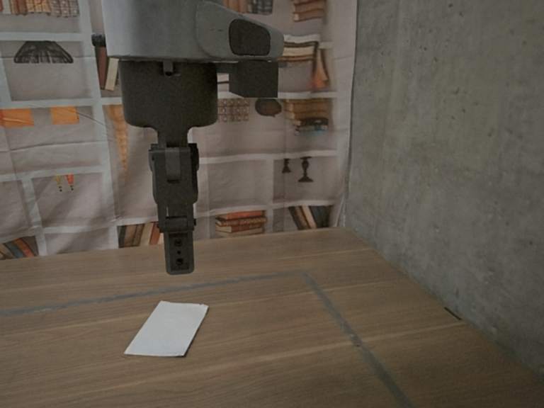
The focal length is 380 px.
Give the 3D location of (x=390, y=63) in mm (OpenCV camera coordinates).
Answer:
(286, -339, 907)

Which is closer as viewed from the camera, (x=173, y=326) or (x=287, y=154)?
(x=173, y=326)

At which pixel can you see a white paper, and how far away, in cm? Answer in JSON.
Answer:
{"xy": [180, 321], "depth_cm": 70.2}

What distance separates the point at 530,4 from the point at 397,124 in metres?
0.366

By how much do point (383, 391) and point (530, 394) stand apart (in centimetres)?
20.9

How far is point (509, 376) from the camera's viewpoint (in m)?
0.575

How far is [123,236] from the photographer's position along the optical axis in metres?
1.021

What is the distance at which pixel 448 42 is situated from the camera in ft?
2.353

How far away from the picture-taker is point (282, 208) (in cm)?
114.5

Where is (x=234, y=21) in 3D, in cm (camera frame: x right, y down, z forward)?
(-2.7, -12.8, 26.5)

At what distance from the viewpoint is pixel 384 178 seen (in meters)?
0.960

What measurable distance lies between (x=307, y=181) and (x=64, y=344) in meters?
0.751

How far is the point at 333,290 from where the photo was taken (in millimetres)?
811

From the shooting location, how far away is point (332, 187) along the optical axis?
114.6 centimetres

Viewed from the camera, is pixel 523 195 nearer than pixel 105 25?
No

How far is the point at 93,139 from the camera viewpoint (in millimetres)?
931

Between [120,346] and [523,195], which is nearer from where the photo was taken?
[523,195]

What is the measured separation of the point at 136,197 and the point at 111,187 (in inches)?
2.77
